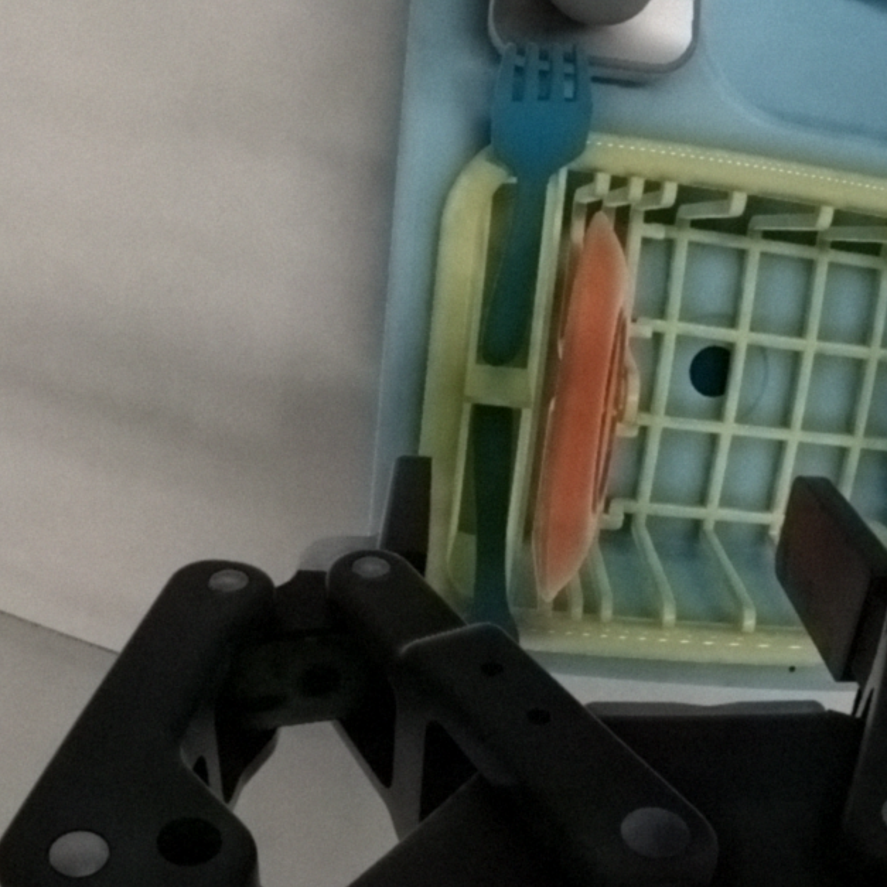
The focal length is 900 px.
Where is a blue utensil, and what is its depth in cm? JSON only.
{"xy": [495, 454], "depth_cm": 25.6}
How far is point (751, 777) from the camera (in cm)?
8.3
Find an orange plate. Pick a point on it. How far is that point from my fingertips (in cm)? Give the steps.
Where the fingertips would meet: pixel (607, 495), depth: about 16.9 cm
Orange plate: pixel (601, 328), depth: about 18.8 cm
Ahead = object depth - fingertip depth = 18.8 - 16.9 = 1.9 cm
Right of the fingertips: about 0.3 cm
Down from the fingertips: about -3.3 cm
Total distance = sqrt(ahead^2 + right^2 + down^2) = sqrt(1.9^2 + 0.3^2 + (-3.3)^2) = 3.8 cm
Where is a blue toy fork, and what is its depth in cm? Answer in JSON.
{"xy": [548, 120], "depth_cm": 20.3}
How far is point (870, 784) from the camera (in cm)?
7.3
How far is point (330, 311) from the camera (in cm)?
33.4
